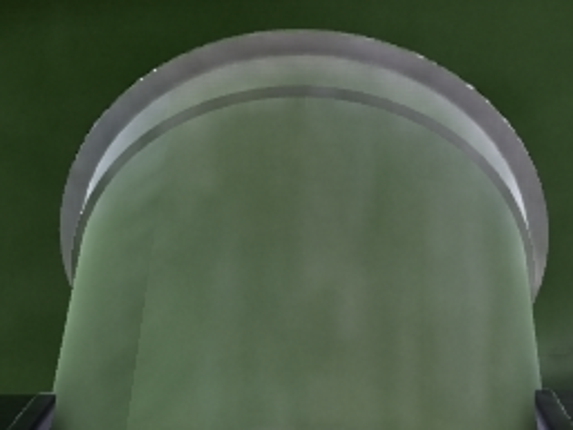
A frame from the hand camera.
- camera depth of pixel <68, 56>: 17.0 cm.
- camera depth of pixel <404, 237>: 7.7 cm.
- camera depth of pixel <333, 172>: 8.2 cm.
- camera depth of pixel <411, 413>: 6.4 cm.
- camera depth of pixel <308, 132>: 8.6 cm.
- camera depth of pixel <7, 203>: 17.7 cm.
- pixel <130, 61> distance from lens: 17.1 cm.
